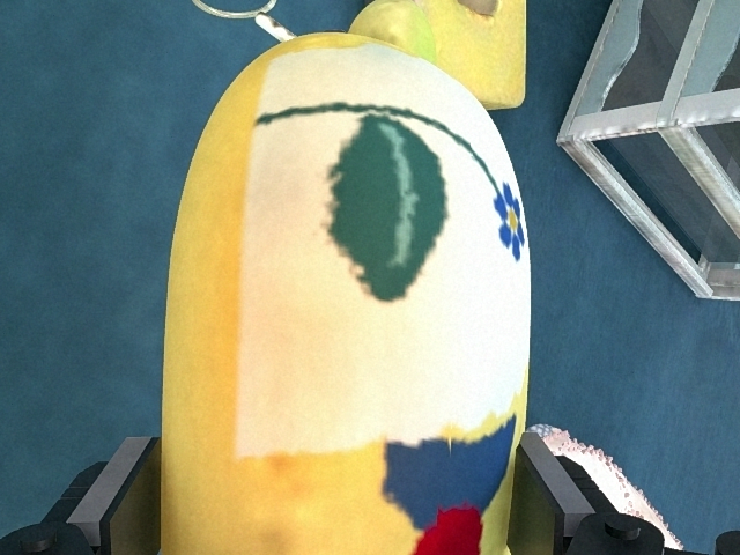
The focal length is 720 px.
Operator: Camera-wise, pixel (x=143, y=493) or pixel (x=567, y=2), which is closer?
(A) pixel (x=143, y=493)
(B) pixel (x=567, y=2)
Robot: (A) pixel (x=143, y=493)
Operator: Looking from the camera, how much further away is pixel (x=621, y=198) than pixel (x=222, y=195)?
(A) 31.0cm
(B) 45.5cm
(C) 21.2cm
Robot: (A) 31.0cm
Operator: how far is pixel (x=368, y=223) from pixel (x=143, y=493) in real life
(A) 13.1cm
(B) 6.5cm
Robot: (B) 6.5cm
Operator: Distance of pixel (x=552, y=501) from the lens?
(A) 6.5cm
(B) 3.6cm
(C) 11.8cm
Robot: (C) 11.8cm
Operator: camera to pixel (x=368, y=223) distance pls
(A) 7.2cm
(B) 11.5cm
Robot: (B) 11.5cm
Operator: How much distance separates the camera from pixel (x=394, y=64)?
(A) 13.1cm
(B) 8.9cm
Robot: (A) 13.1cm
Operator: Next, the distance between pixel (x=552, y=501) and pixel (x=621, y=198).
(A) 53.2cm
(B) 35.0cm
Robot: (B) 35.0cm
